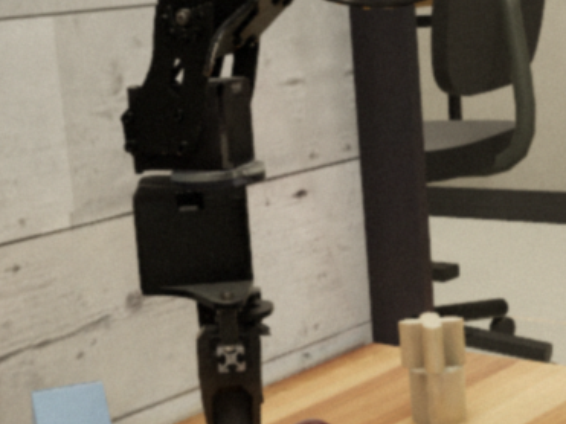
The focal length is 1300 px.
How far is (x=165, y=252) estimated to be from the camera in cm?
52.9

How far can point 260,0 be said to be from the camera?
50.0 centimetres

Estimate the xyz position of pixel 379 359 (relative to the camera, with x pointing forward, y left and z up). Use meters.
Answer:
(0.806, -0.060, -0.091)

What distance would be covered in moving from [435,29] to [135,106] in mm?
1669

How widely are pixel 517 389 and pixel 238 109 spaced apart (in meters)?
0.282

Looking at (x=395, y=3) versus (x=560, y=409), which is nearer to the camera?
(x=395, y=3)

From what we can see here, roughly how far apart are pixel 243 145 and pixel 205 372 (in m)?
0.096

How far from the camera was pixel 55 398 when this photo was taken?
0.523 meters

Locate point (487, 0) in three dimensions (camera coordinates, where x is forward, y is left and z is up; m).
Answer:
(2.260, -0.353, 0.365)

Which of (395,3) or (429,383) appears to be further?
(429,383)

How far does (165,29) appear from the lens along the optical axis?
51.3 centimetres

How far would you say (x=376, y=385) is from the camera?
75.4cm

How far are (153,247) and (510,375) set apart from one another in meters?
0.300

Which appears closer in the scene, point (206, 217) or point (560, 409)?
point (206, 217)

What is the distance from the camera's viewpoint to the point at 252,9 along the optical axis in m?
0.512

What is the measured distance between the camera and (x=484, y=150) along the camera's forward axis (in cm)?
231.9

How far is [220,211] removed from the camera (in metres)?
0.527

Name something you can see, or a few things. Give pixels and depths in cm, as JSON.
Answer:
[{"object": "wooden cylinder", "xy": [438, 395], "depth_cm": 66.9}, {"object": "wooden plus", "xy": [438, 337], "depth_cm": 66.3}]
